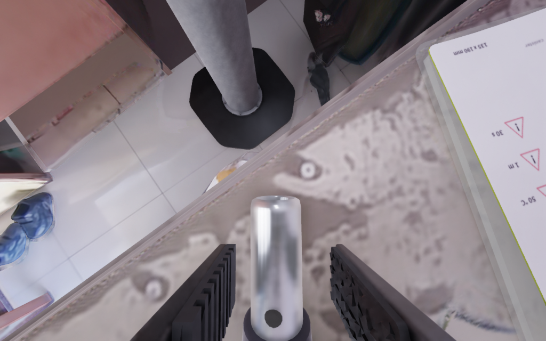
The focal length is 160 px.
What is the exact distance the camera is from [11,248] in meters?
0.808

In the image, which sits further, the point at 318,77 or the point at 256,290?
the point at 318,77

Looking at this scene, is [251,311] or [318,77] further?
[318,77]

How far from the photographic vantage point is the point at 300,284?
68mm

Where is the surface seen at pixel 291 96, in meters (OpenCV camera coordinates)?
(0.099, -0.398, 0.882)

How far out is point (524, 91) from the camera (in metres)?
0.084

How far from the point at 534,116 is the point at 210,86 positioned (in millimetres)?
1016

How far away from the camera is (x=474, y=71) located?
0.281ft

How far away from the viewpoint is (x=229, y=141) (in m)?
0.868

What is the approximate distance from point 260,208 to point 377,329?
0.046 meters

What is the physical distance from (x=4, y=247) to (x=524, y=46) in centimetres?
167.5

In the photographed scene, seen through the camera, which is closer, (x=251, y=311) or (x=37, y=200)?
(x=251, y=311)

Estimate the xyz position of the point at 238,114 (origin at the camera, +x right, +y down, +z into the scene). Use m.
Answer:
(-0.184, -0.296, 0.863)

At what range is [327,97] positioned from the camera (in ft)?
2.960

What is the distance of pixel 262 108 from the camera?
877 mm

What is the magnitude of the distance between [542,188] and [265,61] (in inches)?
40.35

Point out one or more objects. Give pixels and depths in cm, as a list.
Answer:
- blue shoes (34, 209): 82.2 cm
- dark bag (321, 25): 86.6 cm
- dark grey strip (322, 81): 90.5 cm

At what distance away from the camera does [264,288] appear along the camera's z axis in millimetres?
63
